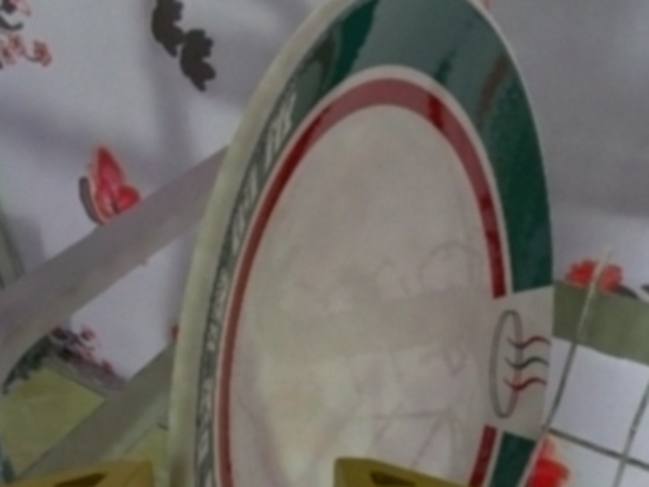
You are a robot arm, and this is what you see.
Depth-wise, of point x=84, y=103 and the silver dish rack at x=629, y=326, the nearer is the silver dish rack at x=629, y=326.
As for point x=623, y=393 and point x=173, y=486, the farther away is point x=623, y=393.
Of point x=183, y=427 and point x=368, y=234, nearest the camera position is point x=183, y=427.
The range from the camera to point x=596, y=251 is 39.1 cm.
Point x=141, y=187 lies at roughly 58.5 cm from the camera.
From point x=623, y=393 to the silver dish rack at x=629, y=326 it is 16.8 cm.
